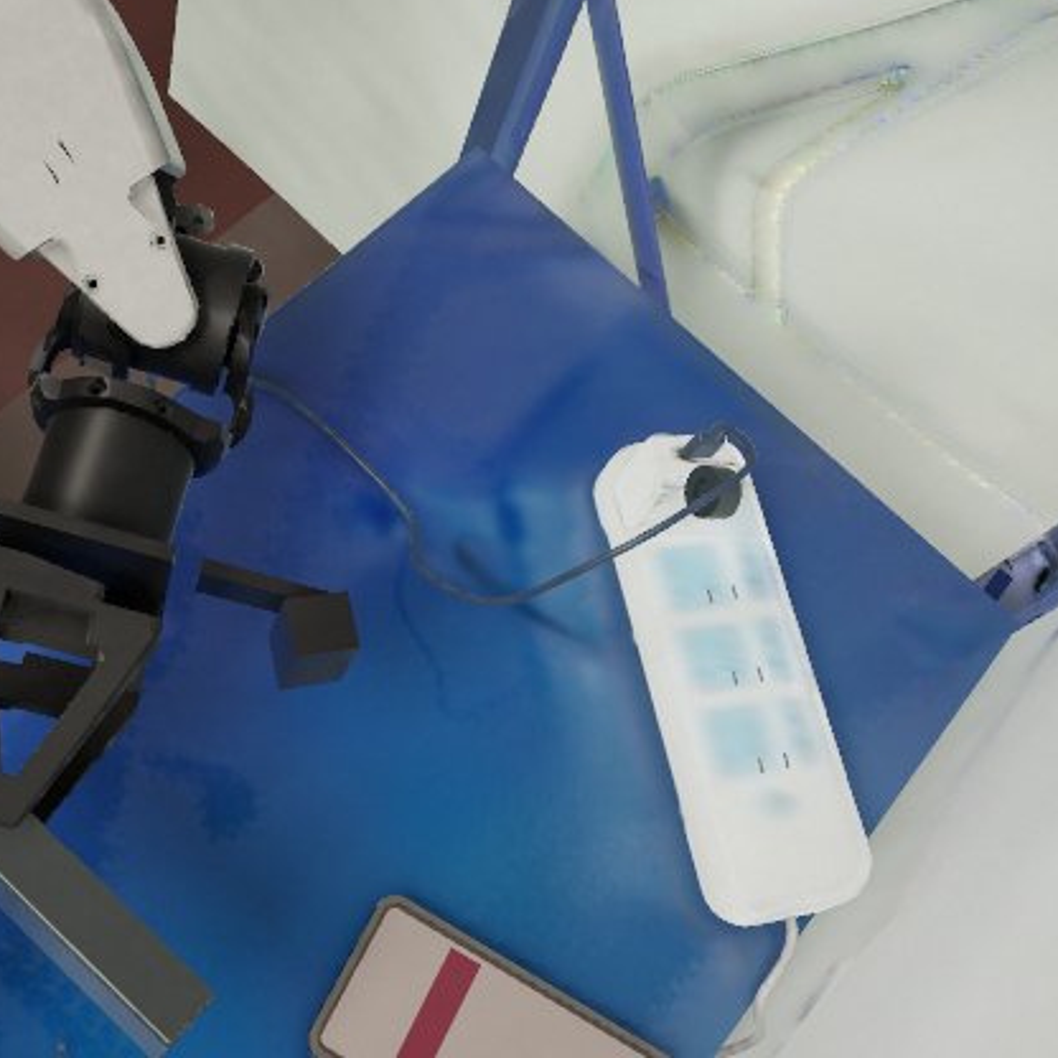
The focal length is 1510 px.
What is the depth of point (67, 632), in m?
0.494
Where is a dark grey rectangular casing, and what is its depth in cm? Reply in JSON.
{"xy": [90, 977], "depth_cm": 47.9}
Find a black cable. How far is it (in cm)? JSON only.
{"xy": [723, 492], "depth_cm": 63.1}
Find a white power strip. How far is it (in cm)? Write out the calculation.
Pixel: (776, 754)
Edges: (658, 732), (816, 682)
Span in the image = √((816 - 658)² + (732 - 682)²) = 166 px
Real span ≈ 8.0 cm
Distance from the camera = focal length · real span / span in the image = 1510 · 8.0 / 166 = 72.8 cm
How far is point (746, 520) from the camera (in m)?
0.757
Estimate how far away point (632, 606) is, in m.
0.744
